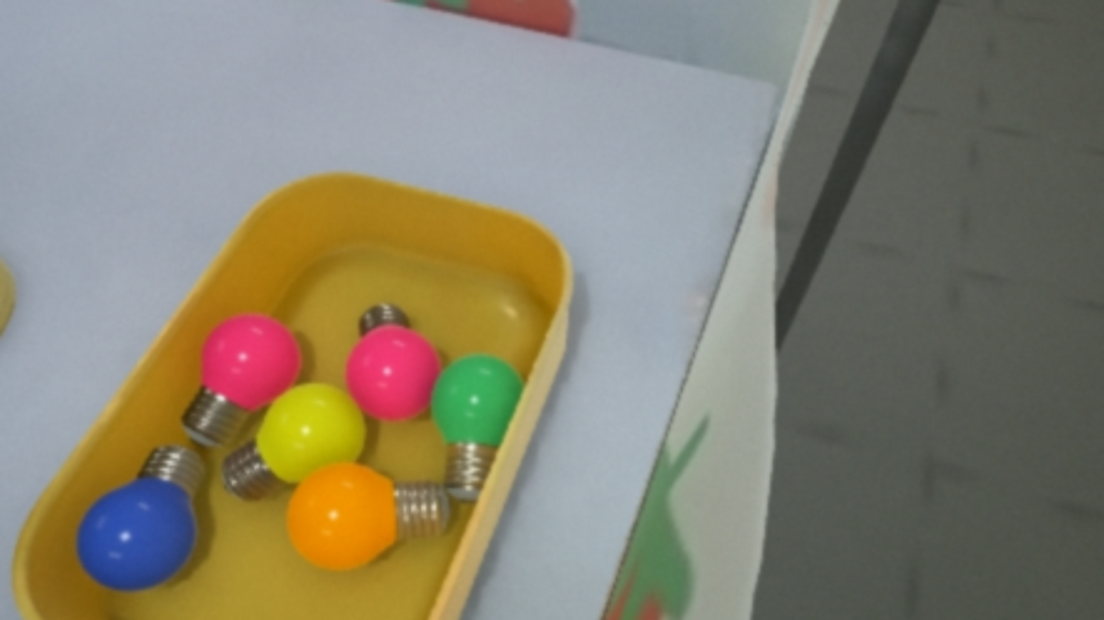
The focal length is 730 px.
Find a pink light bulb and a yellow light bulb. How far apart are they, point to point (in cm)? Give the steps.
Pink light bulb: at (265, 352), depth ≈ 32.7 cm
Yellow light bulb: at (290, 454), depth ≈ 30.4 cm
Gap in the image plane ≈ 4.7 cm
Depth gap = 32.7 - 30.4 = 2.3 cm
Distance = √(gap in the image plane² + depth gap²) = √(4.7² + 2.3²) = 5.2 cm
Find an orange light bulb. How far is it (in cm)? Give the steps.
Pixel: (347, 529)
Opposite edges: (286, 516), (448, 516)
Apparent size = 448 - 286 = 162 px
Physical size ≈ 6.4 cm
Depth = focal length · physical size / apparent size = 730 · 6.4 / 162 = 28.8 cm
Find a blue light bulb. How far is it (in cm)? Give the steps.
Pixel: (158, 531)
Opposite edges: (119, 488), (186, 564)
Apparent size = √((186 - 119)² + (564 - 488)²) = 101 px
Physical size ≈ 4.1 cm
Depth = focal length · physical size / apparent size = 730 · 4.1 / 101 = 29.6 cm
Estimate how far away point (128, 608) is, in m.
0.31
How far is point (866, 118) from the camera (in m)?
0.54
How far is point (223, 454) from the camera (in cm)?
34.4
